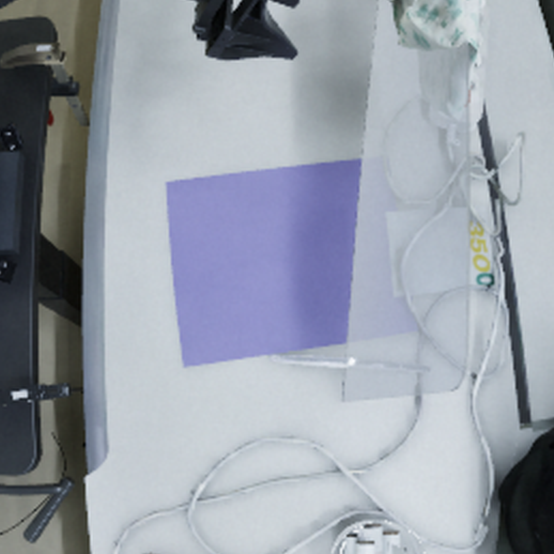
As far as I can tell, the purple sheet seen at (268, 249) is 0.852 metres from the camera.
The spot at (232, 354) lies at roughly 0.818 metres from the camera.
With the transparent screen seen at (422, 140) set to zero depth, the spot at (279, 473) sits at 0.196 metres.
